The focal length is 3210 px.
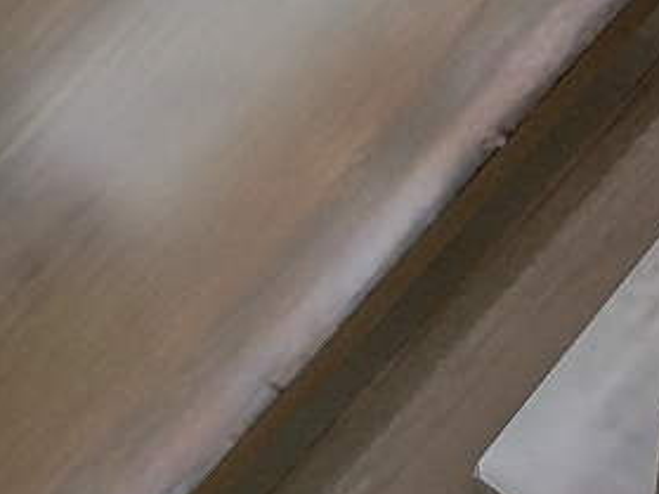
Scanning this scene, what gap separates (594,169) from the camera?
1041mm

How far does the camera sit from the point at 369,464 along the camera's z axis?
3.294 ft

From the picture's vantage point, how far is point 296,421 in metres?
1.919

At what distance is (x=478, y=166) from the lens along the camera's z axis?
100.3cm

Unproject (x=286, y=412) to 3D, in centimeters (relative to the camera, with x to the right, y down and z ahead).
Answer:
(-1.3, 5.1, 99.0)

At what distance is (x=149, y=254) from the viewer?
1001 mm

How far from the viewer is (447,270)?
1952mm

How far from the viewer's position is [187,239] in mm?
1001

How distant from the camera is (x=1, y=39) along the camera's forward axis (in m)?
1.039

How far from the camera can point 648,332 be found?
3.218 ft
